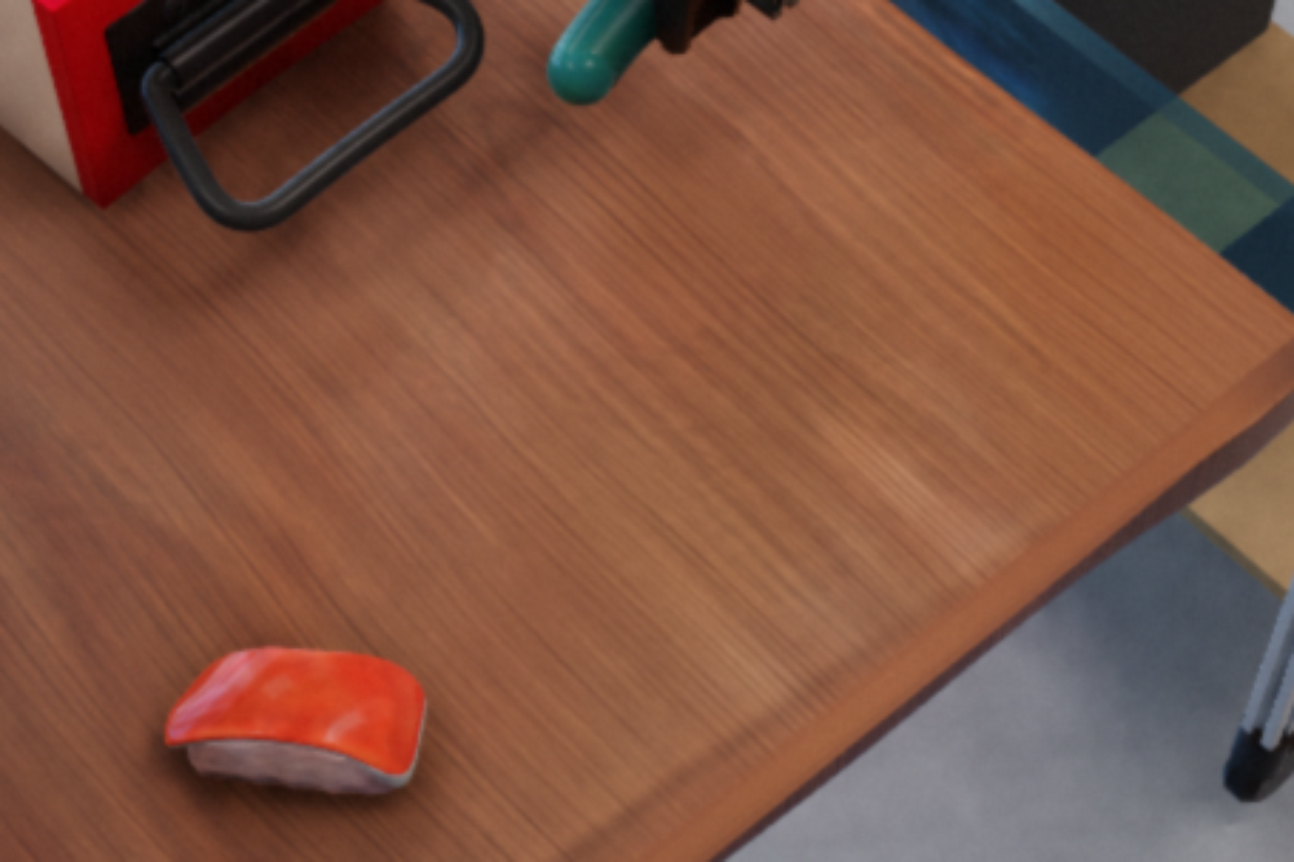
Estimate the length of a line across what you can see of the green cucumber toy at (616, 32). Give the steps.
Physical size ≈ 2.1 cm
Endpoints: (583, 5), (642, 53)
Apparent size = √((642 − 583)² + (53 − 5)²) = 76 px
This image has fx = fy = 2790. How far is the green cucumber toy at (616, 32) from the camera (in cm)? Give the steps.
Depth = focal length × physical size ÷ apparent size = 2790 × 2.1 ÷ 76 = 77.1 cm
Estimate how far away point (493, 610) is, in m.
0.733
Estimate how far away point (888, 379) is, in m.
0.772
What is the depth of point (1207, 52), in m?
1.526
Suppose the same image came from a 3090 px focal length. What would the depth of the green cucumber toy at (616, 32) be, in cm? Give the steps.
Depth = focal length × physical size ÷ apparent size = 3090 × 2.1 ÷ 76 = 85.4 cm
